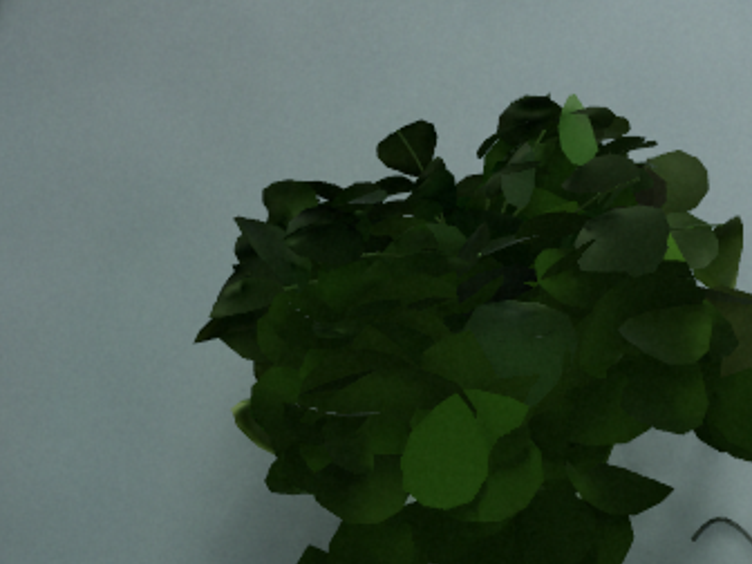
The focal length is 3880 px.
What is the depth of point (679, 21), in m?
2.740
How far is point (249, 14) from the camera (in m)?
2.731
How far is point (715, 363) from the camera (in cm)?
225.5
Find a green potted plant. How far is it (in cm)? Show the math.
Position in the image: (513, 307)
Edge pixels: (249, 438), (738, 270)
Span in the image = √((738 - 249)² + (438 - 270)²) = 517 px
Actual span ≈ 32.5 cm
Depth = focal length · actual span / span in the image = 3880 · 32.5 / 517 = 243.9 cm
